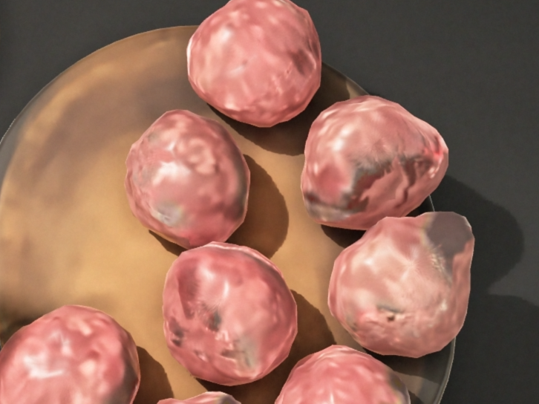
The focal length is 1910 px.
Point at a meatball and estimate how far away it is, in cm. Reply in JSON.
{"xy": [372, 180], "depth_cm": 89.7}
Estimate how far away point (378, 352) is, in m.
0.906
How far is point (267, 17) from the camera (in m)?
0.925
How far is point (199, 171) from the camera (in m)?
0.896
